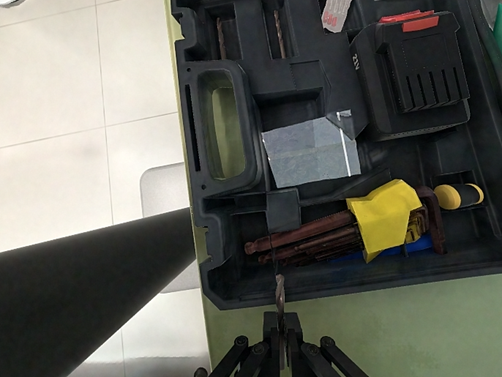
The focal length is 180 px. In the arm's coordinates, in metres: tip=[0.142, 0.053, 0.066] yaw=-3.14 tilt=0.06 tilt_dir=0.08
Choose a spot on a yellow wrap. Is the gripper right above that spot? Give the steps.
Yellow wrap: at (374, 216)
Spot straight below the gripper: (278, 276)
Error right in the picture: about 0.071 m
Error up in the picture: about 0.067 m
Picture right, in the arm's axes = (cos(yaw), sin(yaw)) = (cos(-3.14), sin(-3.14)) = (-1.000, -0.002)
Picture up, in the arm's axes = (-sin(yaw), cos(yaw)) = (0.002, -1.000)
Move = error right * picture right + error up * picture up = 0.071 * (-1.000, -0.002) + 0.067 * (0.002, -1.000) = (-0.071, -0.067) m
New position = tip + move = (0.142, 0.053) + (-0.071, -0.067) = (0.071, -0.014) m
Distance to move = sqrt((-0.071)^2 + (-0.067)^2) = 0.098 m
Lined up (within 0.02 m)? 0.098 >= 0.02, so no
